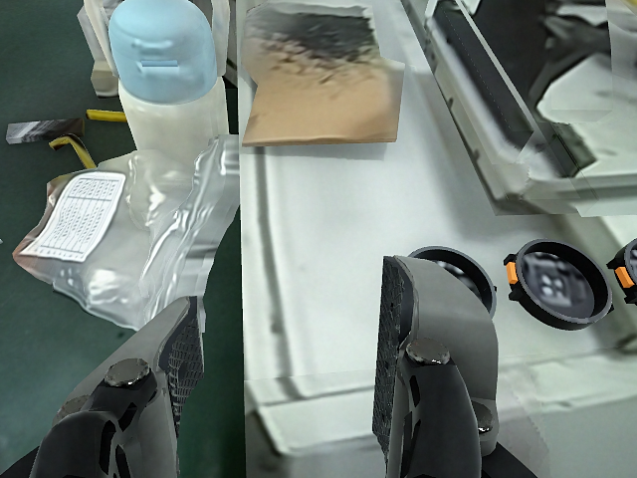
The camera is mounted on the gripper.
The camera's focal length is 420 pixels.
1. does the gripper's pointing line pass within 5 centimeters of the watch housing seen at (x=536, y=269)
no
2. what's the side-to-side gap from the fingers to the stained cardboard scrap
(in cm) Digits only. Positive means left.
-1.1
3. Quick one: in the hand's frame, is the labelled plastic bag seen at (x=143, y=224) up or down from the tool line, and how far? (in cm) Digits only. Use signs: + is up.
-4.4
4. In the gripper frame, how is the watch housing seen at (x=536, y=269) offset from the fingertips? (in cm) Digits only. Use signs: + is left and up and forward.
[-12.1, -2.6, 7.7]
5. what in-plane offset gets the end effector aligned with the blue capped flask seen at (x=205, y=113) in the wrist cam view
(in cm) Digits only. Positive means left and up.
[7.7, 3.6]
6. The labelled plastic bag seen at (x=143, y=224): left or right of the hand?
left
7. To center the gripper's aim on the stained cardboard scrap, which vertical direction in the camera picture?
up
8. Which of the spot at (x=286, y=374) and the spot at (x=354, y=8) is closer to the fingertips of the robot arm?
spot at (x=286, y=374)
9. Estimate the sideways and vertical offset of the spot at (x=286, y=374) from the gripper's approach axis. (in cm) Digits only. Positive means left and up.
[0.5, -4.8]
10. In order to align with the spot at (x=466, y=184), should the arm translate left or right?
right
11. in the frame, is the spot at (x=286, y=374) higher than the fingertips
no
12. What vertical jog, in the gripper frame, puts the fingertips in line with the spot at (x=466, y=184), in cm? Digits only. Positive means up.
0.4
